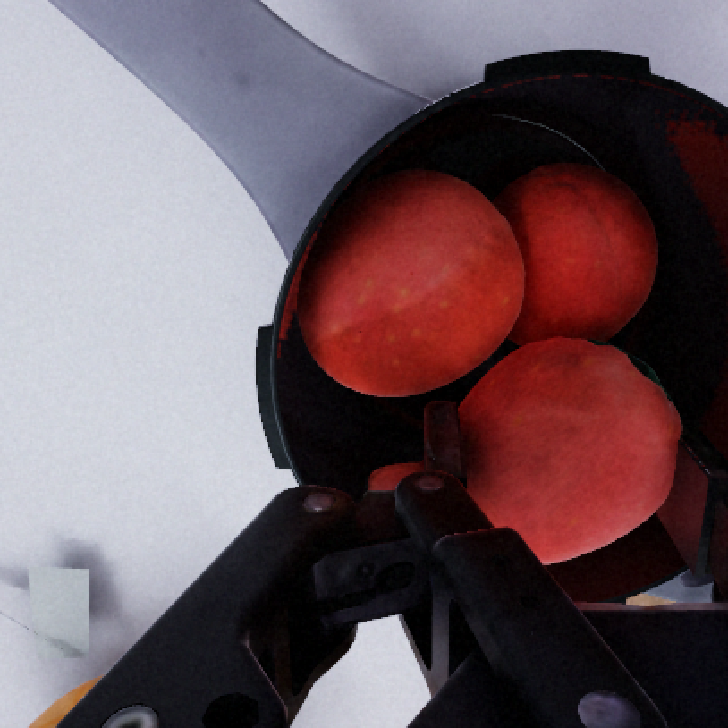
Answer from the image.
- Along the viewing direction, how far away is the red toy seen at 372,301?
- 0.143 m, roughly.
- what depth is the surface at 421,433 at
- Approximately 0.224 m.
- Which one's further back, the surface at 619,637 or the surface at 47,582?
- Probably the surface at 47,582.
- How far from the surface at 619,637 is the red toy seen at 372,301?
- My estimate is 0.077 m.
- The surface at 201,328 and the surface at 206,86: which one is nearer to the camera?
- The surface at 206,86 is nearer the lens.
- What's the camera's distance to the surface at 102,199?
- I'd say 0.204 m.
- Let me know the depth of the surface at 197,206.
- About 0.207 m from the camera.
